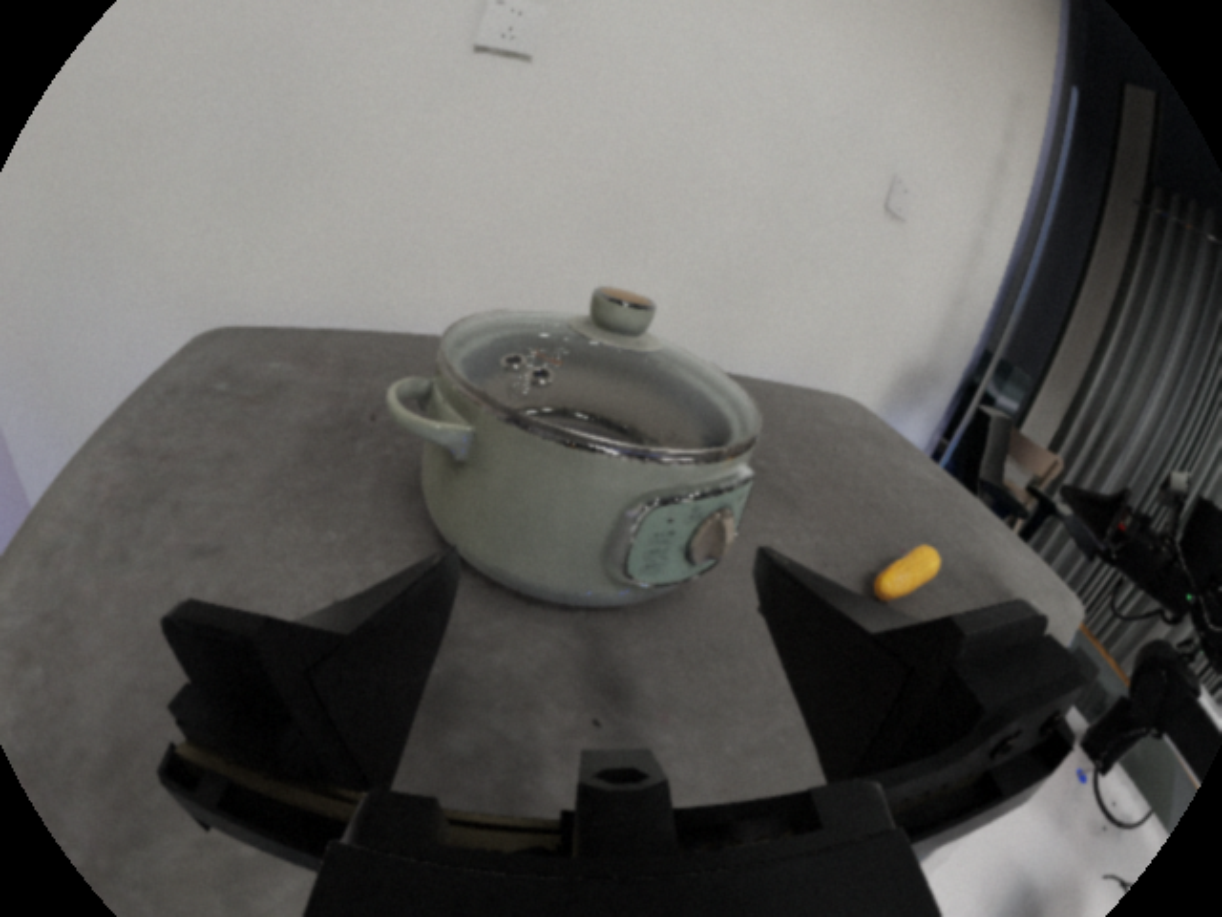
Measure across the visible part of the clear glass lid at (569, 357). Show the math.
Physical size ≈ 23.0 cm
Opposite edges: (448, 327), (757, 405)
Size in the image = √((757 − 448)² + (405 − 327)²) = 319 px
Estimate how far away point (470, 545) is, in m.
0.277
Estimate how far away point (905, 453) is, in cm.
82.5
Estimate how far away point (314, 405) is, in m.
0.429
